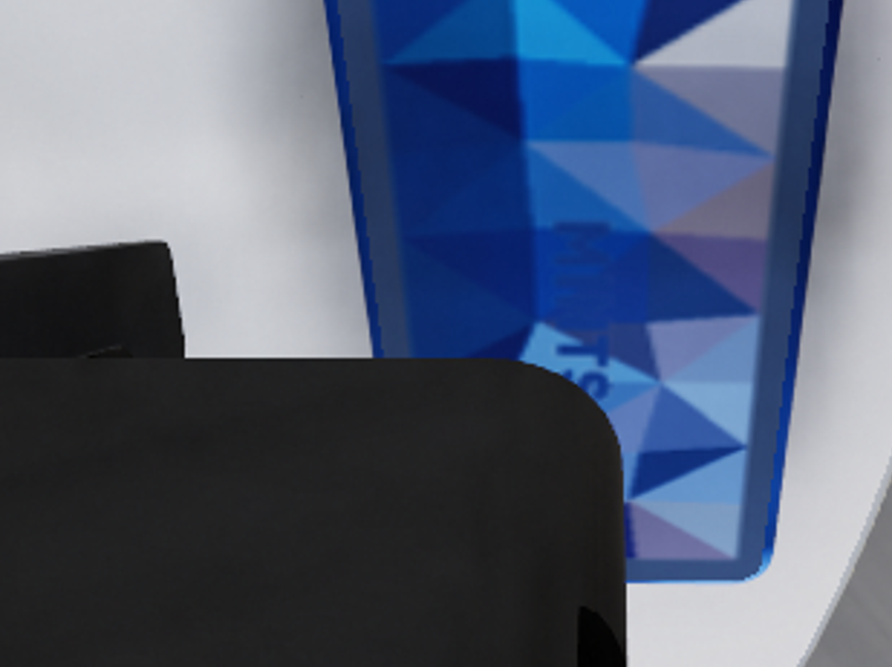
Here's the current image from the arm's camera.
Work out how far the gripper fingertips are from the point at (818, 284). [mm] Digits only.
35

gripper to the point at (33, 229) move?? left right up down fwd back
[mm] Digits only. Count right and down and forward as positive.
-67, -2, +16

